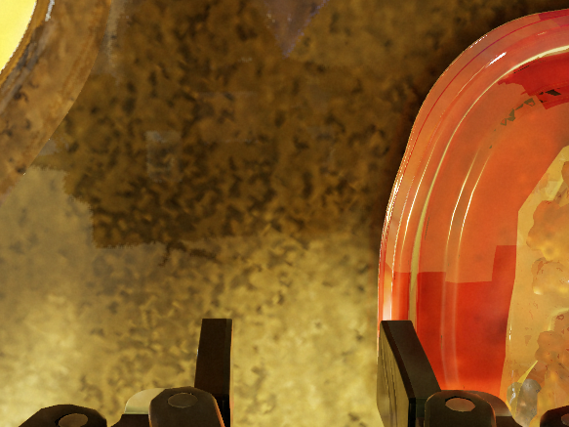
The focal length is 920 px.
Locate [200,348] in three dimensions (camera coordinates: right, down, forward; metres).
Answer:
(-0.017, 0.027, 0.183)

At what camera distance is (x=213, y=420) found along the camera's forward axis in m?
0.151

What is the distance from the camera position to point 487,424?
0.152m

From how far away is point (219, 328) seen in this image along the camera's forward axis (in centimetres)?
19.3

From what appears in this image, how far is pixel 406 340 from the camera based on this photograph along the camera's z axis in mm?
191

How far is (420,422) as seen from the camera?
0.543 feet

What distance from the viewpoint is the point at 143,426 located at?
160mm

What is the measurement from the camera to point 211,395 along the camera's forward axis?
0.160 meters

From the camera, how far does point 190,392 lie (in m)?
0.160

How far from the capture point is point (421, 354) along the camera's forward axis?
18.4 cm
